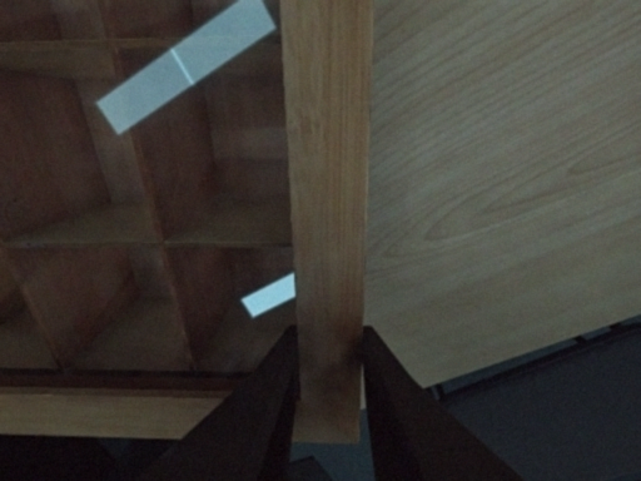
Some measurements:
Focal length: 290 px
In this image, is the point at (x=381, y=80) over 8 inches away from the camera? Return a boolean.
false
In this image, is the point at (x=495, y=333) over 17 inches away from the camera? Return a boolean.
false
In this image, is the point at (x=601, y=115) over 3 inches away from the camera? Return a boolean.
true
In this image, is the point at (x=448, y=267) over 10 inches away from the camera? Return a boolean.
false
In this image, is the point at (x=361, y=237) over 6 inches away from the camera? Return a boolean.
false
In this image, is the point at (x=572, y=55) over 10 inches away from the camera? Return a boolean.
false
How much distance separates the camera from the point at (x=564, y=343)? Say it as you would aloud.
thirty-eight inches
